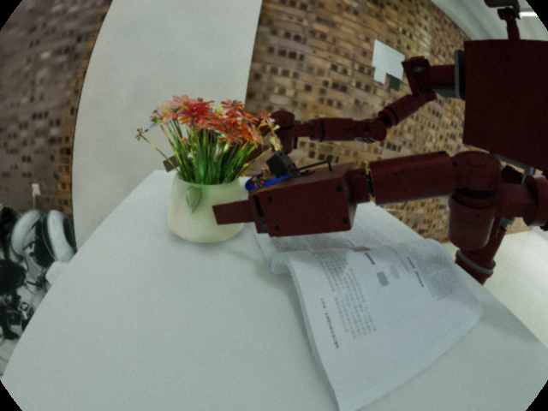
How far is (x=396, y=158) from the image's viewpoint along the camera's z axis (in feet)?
0.64

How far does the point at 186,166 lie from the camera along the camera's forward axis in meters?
0.27

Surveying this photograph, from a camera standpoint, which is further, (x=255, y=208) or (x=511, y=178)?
(x=511, y=178)

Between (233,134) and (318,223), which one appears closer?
(318,223)

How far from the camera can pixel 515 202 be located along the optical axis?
13.1 cm

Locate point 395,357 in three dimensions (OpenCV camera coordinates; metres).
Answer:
(0.101, 0.127, 0.137)

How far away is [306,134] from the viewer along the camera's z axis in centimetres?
53.9

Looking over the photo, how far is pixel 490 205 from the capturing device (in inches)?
5.85

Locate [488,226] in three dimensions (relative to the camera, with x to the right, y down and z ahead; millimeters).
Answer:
(230, 23, 161)

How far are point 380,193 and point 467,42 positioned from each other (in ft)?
2.00

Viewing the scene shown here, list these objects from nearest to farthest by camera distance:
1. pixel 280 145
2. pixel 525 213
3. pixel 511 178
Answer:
1. pixel 525 213
2. pixel 280 145
3. pixel 511 178

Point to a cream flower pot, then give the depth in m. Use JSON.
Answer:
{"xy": [190, 199], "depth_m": 0.249}

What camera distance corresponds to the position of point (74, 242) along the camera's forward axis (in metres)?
0.87

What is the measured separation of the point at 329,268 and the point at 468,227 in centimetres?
16.1

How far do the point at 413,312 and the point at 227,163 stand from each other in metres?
0.27

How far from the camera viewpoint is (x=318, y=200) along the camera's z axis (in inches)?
6.76

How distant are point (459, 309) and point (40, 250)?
1562mm

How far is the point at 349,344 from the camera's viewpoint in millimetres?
146
